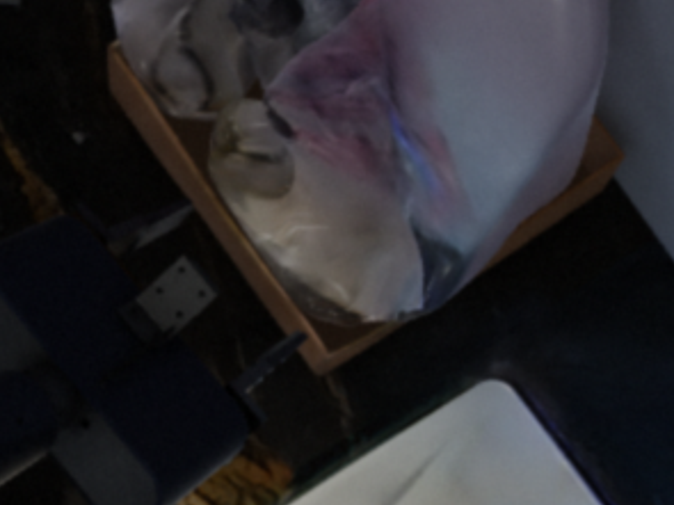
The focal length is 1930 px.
How far does the camera sit from the crumpled wrapping at (209, 71)?
A. 47 inches
B. 31 inches
Answer: A
Give me the range from the camera to the spot at (350, 55).
A. 43 inches
B. 30 inches
Answer: A
I want to know how far the spot at (314, 135) is from the camera.
A. 66 inches
B. 98 inches
C. 45 inches
D. 144 inches
Answer: C
i need the depth for the spot at (373, 199)
A. 45 inches
B. 94 inches
C. 197 inches
D. 412 inches
Answer: A
Distance of the spot at (147, 60) from the lens?
A. 32 inches
B. 46 inches
Answer: B
